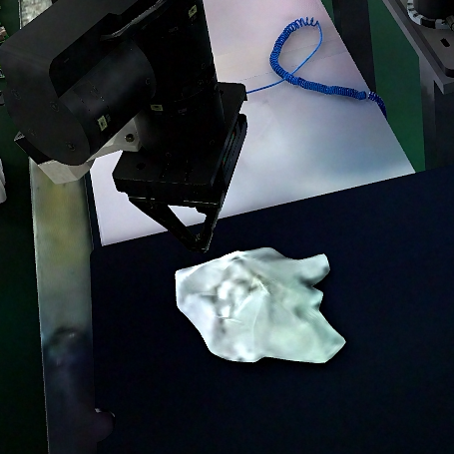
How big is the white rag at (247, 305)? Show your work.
Actual size ≈ 12.1 cm
Opposite edges: (176, 305), (320, 305)
Size in the image = 320 - 176 = 144 px
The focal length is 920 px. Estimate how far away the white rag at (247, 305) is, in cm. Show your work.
Depth = focal length × actual size / size in the image = 920 × 12.1 / 144 = 77.3 cm
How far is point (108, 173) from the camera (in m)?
0.913
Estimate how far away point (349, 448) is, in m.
0.658
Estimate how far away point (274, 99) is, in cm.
97.5
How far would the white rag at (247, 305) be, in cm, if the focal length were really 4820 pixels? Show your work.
Depth = focal length × actual size / size in the image = 4820 × 12.1 / 144 = 405.0 cm
